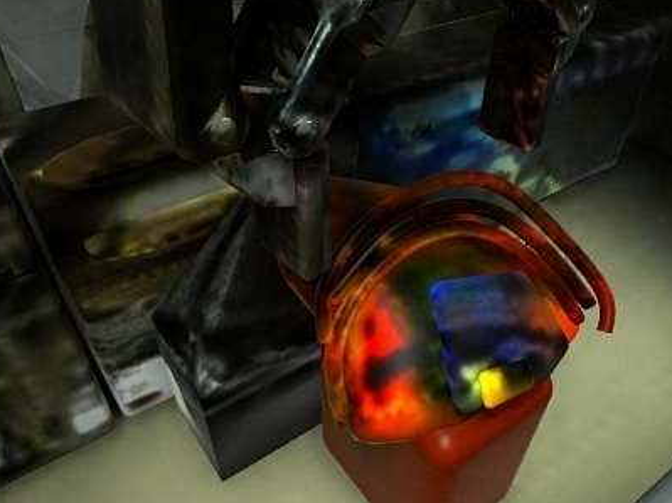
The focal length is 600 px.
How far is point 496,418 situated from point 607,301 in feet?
0.21

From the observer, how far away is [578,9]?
0.16m

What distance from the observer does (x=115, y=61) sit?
0.11 metres

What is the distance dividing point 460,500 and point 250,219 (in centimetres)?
12.6

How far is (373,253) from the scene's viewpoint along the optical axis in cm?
18.0

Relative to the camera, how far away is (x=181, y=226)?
244 mm

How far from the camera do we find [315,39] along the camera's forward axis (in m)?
0.11

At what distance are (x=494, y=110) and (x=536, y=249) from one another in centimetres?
4.9

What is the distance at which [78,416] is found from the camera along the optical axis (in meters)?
0.26

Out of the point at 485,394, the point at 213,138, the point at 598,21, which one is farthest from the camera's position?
the point at 598,21

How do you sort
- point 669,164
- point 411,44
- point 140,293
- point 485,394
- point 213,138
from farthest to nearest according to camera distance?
1. point 669,164
2. point 411,44
3. point 140,293
4. point 485,394
5. point 213,138

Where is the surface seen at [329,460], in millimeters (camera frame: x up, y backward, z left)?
(-94, -267, 3)

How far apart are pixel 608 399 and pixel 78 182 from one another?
25.8 cm

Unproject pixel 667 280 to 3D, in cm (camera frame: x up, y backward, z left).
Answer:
(-1.8, -35.4, -20.6)

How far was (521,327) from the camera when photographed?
177mm

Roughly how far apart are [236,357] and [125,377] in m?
0.07

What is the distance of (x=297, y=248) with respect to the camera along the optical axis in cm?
14.5

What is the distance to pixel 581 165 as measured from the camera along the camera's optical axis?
405 mm

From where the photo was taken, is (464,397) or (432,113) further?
(432,113)

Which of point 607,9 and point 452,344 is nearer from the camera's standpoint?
point 452,344

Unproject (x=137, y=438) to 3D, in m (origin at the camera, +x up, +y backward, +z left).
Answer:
(-0.085, -0.276, 0.090)

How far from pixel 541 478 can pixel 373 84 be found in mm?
205

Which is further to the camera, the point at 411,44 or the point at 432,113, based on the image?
the point at 411,44
